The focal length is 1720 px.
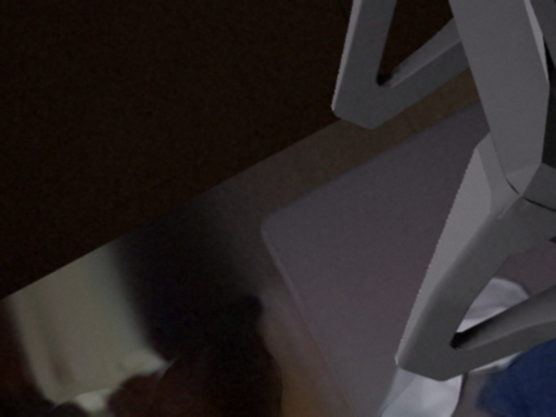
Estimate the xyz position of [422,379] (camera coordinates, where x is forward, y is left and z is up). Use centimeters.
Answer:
(152.6, -12.8, -15.2)

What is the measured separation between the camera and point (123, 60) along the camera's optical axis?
2.013m

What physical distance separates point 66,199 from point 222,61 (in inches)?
10.17

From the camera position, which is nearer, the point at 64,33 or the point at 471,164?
the point at 471,164

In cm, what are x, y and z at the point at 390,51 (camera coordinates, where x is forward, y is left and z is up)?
(213.5, -13.9, 19.5)

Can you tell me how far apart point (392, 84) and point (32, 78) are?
60.81 inches

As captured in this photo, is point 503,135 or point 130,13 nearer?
point 503,135

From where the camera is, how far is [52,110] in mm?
2024

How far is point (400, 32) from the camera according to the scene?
2.121 m

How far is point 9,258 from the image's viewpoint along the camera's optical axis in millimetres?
2141

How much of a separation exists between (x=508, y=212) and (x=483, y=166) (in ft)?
0.042

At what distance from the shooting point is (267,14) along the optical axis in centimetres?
204.0

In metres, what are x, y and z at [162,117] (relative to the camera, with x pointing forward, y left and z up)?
(2.083, 0.140, 0.110)

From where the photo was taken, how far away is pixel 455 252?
381mm

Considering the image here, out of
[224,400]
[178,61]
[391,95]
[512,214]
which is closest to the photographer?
[512,214]

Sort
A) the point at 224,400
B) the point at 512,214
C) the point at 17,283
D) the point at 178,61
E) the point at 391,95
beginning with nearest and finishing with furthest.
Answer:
the point at 512,214 < the point at 391,95 < the point at 224,400 < the point at 178,61 < the point at 17,283

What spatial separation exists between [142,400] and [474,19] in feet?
5.309

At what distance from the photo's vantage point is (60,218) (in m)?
2.128

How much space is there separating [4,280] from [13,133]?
24.0 centimetres

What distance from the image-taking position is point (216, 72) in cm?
206.7

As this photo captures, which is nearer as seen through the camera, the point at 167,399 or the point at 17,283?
the point at 167,399

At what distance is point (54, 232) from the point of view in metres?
2.139

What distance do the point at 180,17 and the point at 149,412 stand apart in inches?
17.97
